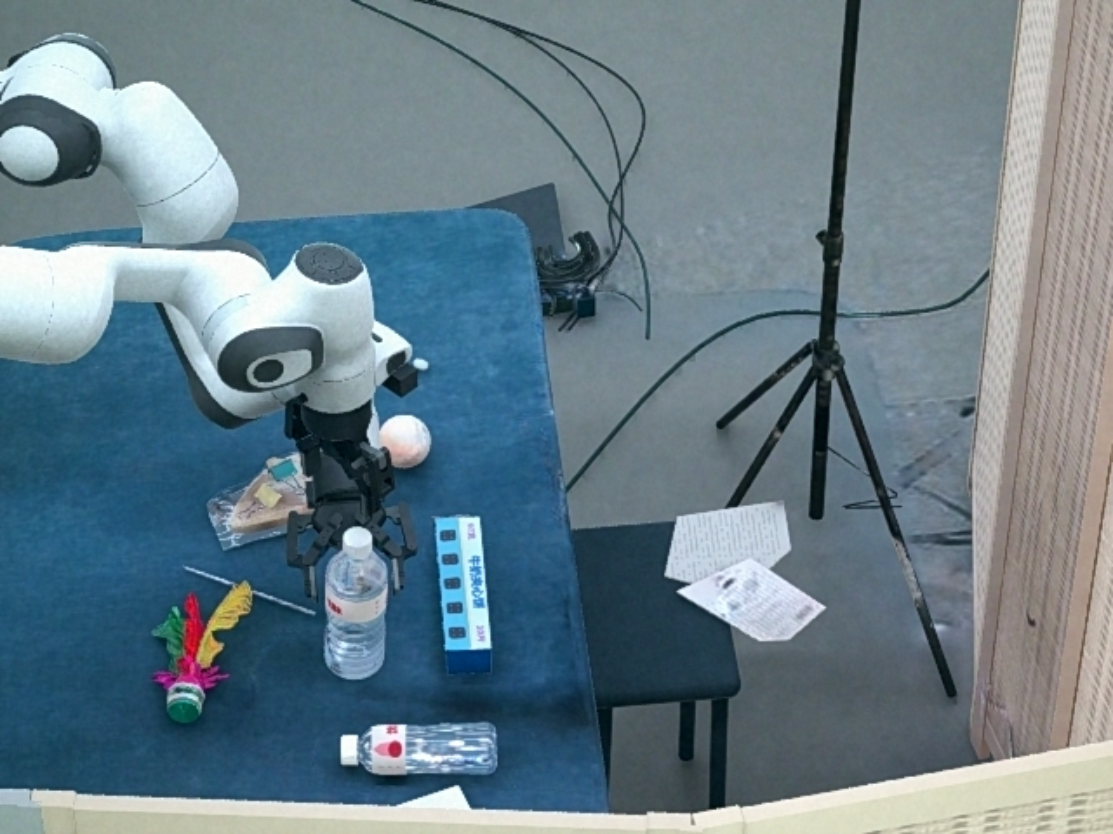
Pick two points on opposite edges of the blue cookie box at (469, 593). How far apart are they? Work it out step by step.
True size ~ 5.3 cm
Edge pixels: (440, 596), (486, 592)
Size in the image = sqrt((486 - 440)**2 + (596 - 592)**2) = 46 px
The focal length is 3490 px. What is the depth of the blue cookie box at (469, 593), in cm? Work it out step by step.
Depth = focal length * true size / size in the image = 3490 * 5.3 / 46 = 402.1 cm
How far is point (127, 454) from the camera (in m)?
4.22
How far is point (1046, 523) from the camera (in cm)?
437.9
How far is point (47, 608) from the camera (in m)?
4.04
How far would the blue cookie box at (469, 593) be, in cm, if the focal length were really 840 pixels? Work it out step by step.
Depth = focal length * true size / size in the image = 840 * 5.3 / 46 = 96.8 cm
